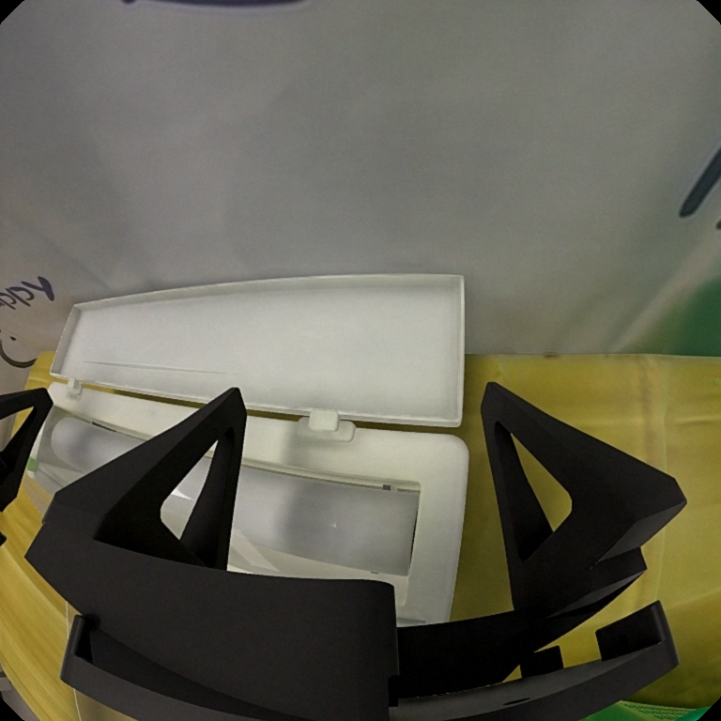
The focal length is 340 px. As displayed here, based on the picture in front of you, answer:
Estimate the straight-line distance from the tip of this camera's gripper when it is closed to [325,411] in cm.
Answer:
3.1

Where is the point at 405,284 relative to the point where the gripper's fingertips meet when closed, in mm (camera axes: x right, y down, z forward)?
(22, -52, 48)

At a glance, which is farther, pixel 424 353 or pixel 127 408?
pixel 127 408

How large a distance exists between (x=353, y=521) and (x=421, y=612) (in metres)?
0.050

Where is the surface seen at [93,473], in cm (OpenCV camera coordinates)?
(-6.0, 2.5, 5.7)

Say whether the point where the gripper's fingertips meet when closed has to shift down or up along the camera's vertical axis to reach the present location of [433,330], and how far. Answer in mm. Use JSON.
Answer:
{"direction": "up", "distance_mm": 28}

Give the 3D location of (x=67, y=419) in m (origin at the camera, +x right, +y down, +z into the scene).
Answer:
(-0.261, 0.052, 0.220)

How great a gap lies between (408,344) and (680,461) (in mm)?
215

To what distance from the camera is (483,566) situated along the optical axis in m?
0.168

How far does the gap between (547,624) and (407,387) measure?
0.112 m

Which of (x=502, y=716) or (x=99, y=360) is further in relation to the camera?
(x=99, y=360)

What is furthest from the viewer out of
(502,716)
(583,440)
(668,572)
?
(668,572)

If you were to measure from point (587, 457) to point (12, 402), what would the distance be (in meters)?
0.282

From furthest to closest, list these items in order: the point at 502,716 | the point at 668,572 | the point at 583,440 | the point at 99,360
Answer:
the point at 99,360
the point at 668,572
the point at 583,440
the point at 502,716

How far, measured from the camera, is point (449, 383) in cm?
14.9

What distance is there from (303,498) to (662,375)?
259 mm

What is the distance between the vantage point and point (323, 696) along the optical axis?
0.088ft

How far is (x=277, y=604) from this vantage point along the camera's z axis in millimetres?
38

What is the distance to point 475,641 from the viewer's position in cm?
6.3

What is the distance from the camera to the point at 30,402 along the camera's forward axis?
149 millimetres

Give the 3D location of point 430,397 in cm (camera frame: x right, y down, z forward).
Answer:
(3.1, 1.7, 14.9)

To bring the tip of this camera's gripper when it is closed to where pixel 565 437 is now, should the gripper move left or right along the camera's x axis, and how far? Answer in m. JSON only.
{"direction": "right", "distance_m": 0.049}

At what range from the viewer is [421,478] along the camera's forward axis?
0.427 feet

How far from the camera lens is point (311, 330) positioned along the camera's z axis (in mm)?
176

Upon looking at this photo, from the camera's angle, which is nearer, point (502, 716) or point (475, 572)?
point (502, 716)

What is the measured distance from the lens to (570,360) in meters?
0.208

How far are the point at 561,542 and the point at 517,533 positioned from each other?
27 mm
